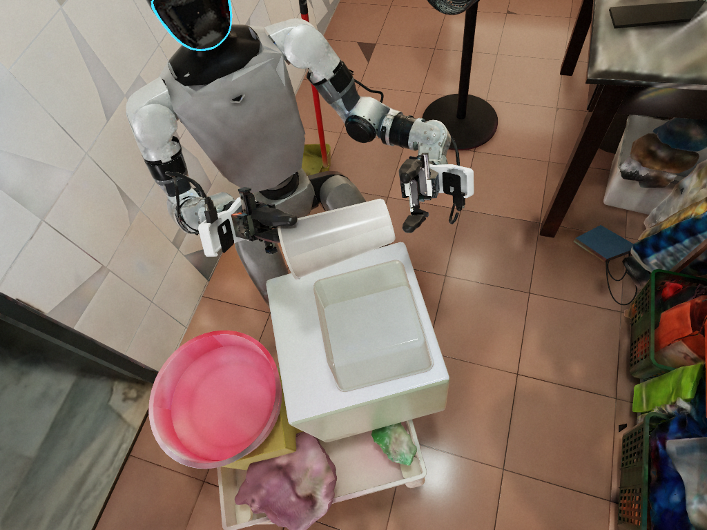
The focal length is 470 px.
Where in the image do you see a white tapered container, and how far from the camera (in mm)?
[362, 230], 634 mm

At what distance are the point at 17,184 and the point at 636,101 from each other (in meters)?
1.46

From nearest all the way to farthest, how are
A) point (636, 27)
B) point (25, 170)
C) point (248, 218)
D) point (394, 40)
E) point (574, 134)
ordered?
point (248, 218) < point (25, 170) < point (636, 27) < point (574, 134) < point (394, 40)

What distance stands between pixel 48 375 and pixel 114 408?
0.32m

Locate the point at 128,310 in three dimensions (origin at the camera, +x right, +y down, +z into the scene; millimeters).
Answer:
(-692, 141, 1434)

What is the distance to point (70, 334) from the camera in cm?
124.7

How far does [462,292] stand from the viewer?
1689mm

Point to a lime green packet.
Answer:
[670,388]

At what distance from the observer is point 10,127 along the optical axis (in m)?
0.98

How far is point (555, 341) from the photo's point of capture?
5.139 ft

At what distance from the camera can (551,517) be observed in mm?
1341

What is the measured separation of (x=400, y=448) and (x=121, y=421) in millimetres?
1081

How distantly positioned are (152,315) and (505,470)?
1.23m

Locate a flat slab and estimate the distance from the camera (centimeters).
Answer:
[665,12], 115.2 centimeters

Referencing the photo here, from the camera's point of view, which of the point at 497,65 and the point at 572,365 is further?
the point at 497,65

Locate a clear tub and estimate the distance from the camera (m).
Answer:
[392,345], 0.719 m

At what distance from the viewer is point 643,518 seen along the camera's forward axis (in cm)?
108.6

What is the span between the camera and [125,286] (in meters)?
1.40

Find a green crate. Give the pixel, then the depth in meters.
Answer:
(666, 295), 1.385 meters

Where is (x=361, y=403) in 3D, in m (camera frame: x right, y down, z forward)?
(0.014, 0.246, 0.827)

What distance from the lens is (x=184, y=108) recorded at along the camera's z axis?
75.5cm

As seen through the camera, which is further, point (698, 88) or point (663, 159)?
point (663, 159)

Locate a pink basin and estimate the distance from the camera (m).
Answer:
(215, 386), 1.073 m
